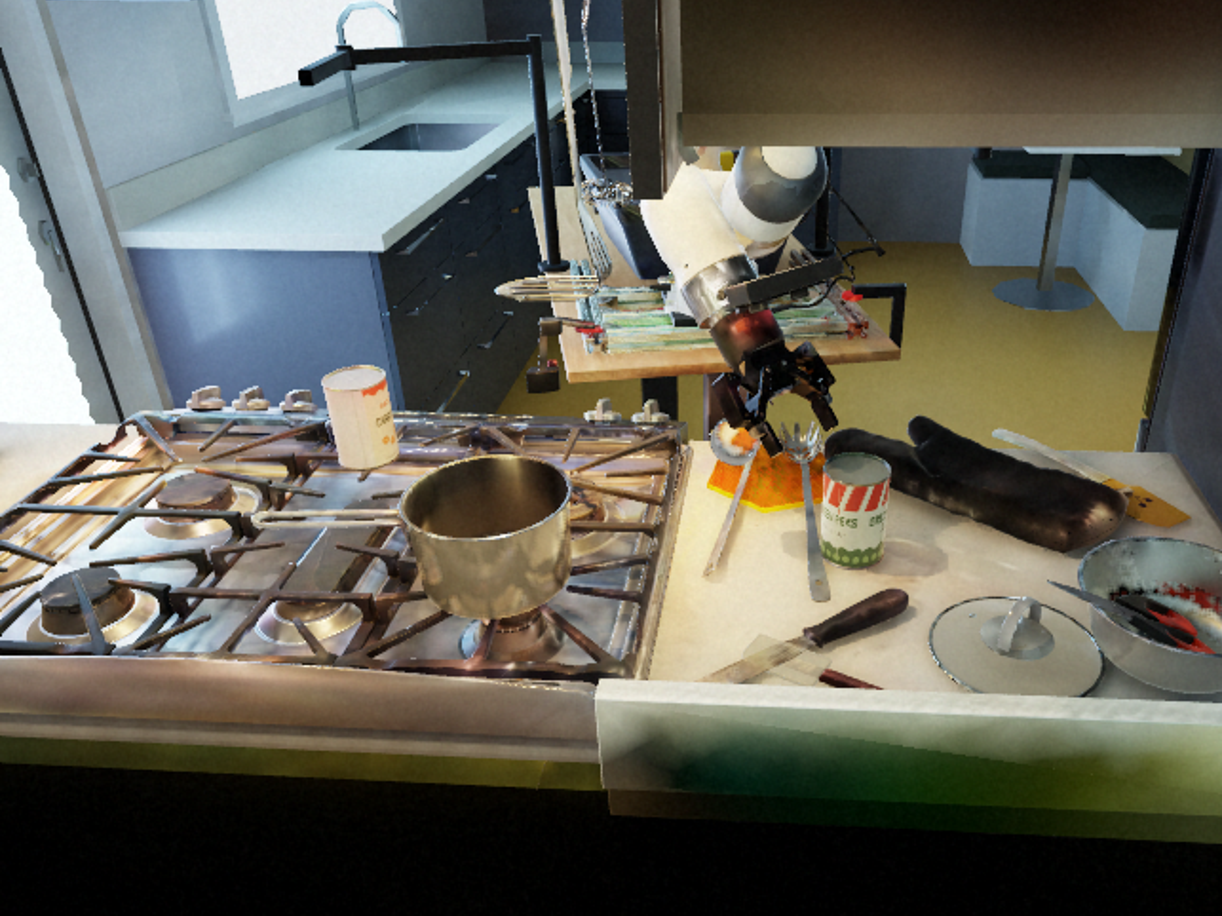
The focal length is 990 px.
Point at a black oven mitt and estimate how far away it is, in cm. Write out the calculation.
Pixel: (928, 476)
Opposite edges: (838, 431), (1115, 528)
Apparent size = sqrt((1115 - 838)^2 + (528 - 431)^2) = 293 px
Actual size ≈ 37.2 cm
Depth = focal length * actual size / apparent size = 990 * 37.2 / 293 = 125.7 cm
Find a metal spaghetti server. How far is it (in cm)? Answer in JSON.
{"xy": [795, 441], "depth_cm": 137.0}
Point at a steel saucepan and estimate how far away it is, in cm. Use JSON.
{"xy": [487, 565], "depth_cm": 93.9}
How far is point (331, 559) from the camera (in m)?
1.150
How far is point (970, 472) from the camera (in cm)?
125.4
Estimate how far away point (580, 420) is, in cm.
145.4
